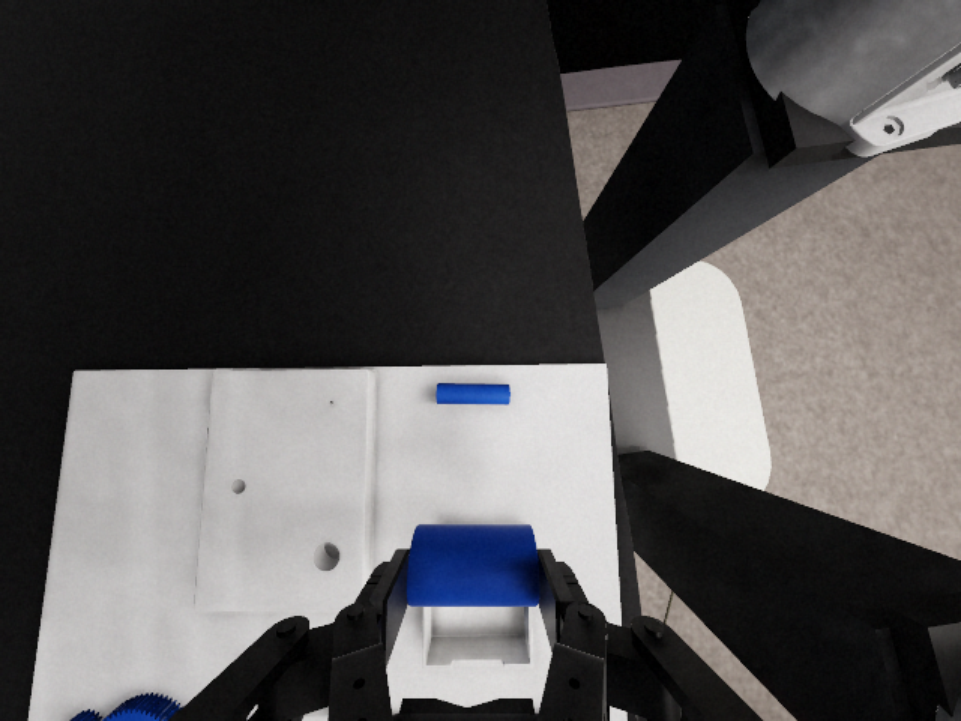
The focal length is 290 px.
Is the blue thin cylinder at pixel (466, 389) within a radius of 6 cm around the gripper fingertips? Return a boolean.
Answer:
False
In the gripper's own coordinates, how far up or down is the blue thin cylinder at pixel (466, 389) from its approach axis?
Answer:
Up: 8.4 cm
